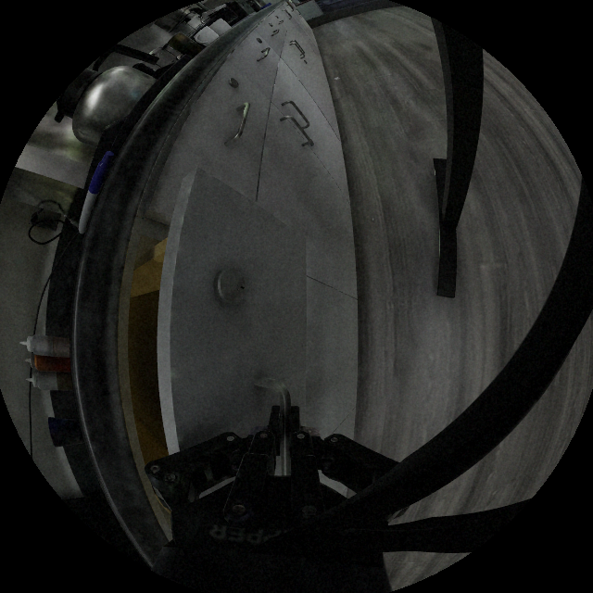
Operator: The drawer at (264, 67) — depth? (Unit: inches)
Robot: around 13.1 in
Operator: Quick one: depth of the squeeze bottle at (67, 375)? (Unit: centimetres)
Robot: around 32.1 cm
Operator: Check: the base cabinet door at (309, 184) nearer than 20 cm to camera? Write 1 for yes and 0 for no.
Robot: 0
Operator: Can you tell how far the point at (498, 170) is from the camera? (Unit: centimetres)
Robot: around 55.0 cm
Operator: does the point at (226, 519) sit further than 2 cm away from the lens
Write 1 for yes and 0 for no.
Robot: 1
